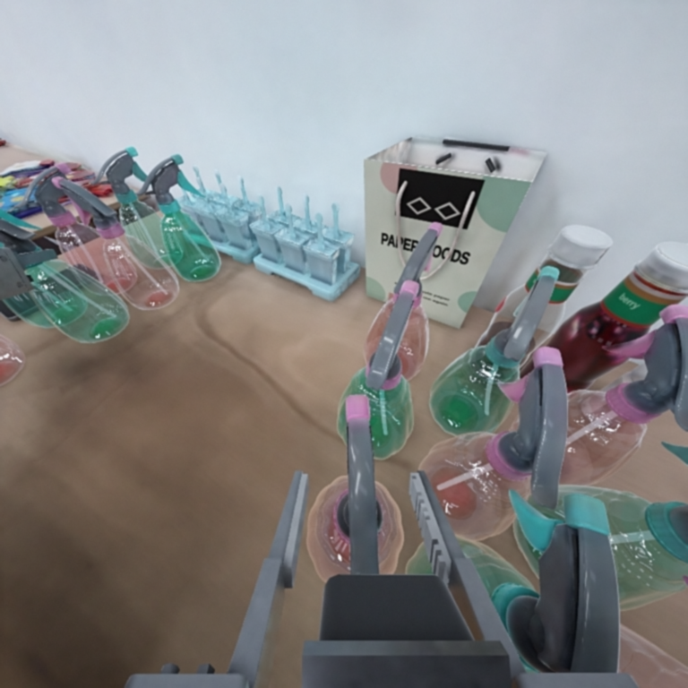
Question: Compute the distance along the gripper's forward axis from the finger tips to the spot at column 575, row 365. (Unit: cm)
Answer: roughly 16.4 cm

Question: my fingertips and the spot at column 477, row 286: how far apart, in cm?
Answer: roughly 33.6 cm

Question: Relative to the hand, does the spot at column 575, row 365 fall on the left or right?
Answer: right

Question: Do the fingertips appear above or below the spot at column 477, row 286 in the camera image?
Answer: below

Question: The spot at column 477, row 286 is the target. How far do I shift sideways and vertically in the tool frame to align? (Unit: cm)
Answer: 18.1 cm to the right, 8.4 cm up

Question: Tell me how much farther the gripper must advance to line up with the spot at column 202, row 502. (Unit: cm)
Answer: roughly 12.1 cm

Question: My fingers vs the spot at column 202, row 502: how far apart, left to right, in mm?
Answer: 162 mm to the left

